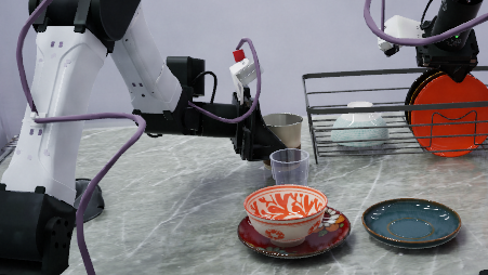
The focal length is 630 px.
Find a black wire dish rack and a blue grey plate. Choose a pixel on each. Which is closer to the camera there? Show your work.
Black wire dish rack: pixel (438, 106), depth ≈ 107.8 cm
Blue grey plate: pixel (429, 224), depth ≈ 91.7 cm
Comparison: 91.7 < 107.8
Answer: blue grey plate
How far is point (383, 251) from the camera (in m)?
0.866
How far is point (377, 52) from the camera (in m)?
1.373
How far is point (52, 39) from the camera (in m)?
0.704
